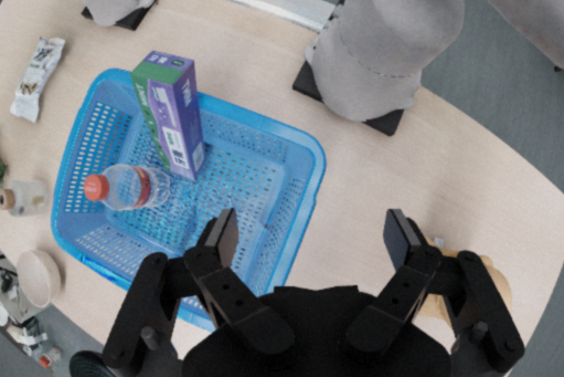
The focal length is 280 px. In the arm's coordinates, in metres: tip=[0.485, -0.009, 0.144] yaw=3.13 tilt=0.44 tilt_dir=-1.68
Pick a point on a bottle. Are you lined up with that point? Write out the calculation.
Bottle: pixel (148, 190)
Going straight down, the gripper lands at: (301, 203)
Offset right in the image ≈ -0.196 m
Offset up in the image ≈ 0.013 m
Image right, in the arm's axes = (cos(yaw), sin(yaw)) = (cos(3.13), sin(3.13)) = (-1.000, 0.012)
Image up, in the arm's axes = (-sin(yaw), cos(yaw)) = (-0.012, -1.000)
Move = offset right × image right + offset up × image up = -0.196 × (-1.000, 0.012) + 0.013 × (-0.012, -1.000) = (0.196, -0.015) m
New position = tip + move = (0.485, -0.009) + (0.196, -0.015) = (0.681, -0.024) m
Length of the move = √(0.196² + (-0.015)²) = 0.197 m
Lined up (within 0.02 m)? 0.197 ≥ 0.02, so no
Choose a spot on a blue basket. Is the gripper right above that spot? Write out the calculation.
Blue basket: pixel (73, 223)
Going straight down, the gripper lands at: (301, 203)
Offset right in the image ≈ -0.353 m
Offset up in the image ≈ -0.040 m
Image right, in the arm's axes = (cos(yaw), sin(yaw)) = (cos(3.13), sin(3.13)) = (-1.000, 0.012)
Image up, in the arm's axes = (-sin(yaw), cos(yaw)) = (-0.012, -1.000)
Move = offset right × image right + offset up × image up = -0.353 × (-1.000, 0.012) + (-0.040) × (-0.012, -1.000) = (0.353, 0.036) m
New position = tip + move = (0.485, -0.009) + (0.353, 0.036) = (0.838, 0.027) m
Length of the move = √(0.353² + 0.036²) = 0.355 m
Lined up (within 0.02 m)? 0.355 ≥ 0.02, so no
